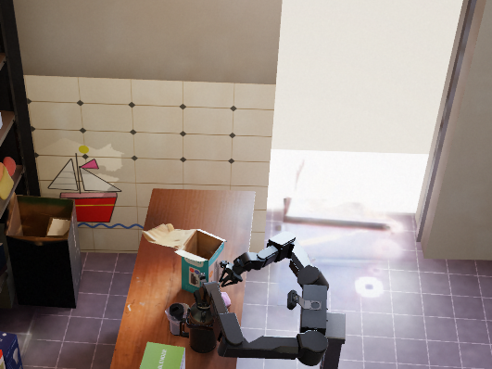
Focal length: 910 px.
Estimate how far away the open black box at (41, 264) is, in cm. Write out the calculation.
Actual size ≈ 69.2 cm
Opposite edges: (39, 305), (46, 197)
Size in pixels = √((46 - 39)² + (305 - 197)²) = 108 px
Depth = focal length × actual size / size in pixels = 910 × 69.2 / 108 = 583.1 cm
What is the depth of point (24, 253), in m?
5.46
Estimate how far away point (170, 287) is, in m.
4.61
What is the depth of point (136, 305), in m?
4.50
